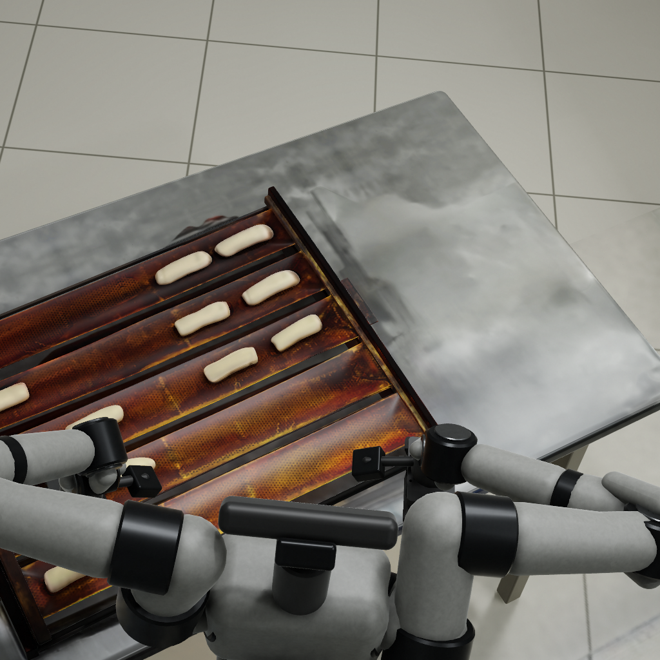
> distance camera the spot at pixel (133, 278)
2.18 m.
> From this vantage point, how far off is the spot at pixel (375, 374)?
2.07 m.
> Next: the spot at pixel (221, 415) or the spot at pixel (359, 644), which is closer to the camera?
The spot at pixel (359, 644).
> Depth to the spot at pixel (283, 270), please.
2.19 m.
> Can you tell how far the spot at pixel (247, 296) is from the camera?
2.15 m.
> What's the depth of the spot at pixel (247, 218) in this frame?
2.27 m.
